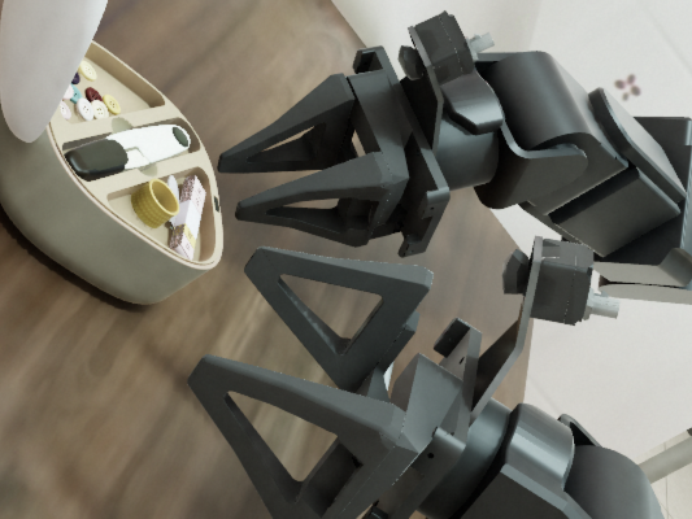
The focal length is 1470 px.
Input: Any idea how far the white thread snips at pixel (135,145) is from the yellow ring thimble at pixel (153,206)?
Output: Approx. 1.4 inches
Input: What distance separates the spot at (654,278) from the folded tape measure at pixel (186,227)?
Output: Approx. 17.8 inches
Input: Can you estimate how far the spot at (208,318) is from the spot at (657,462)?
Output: Approx. 29.2 inches
